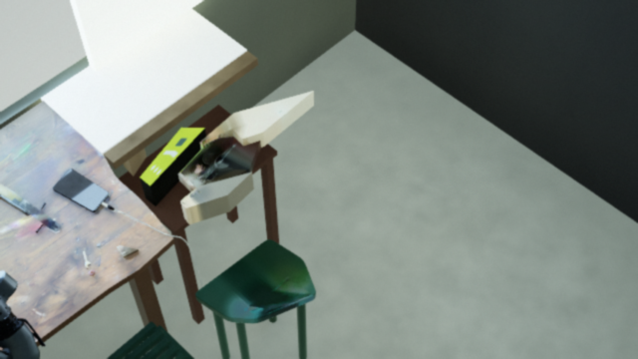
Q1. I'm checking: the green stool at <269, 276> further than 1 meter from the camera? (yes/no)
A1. yes

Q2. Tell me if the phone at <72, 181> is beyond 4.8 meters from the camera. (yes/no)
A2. no

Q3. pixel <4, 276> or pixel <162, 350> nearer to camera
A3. pixel <4, 276>

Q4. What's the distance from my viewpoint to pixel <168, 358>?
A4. 2.59 meters

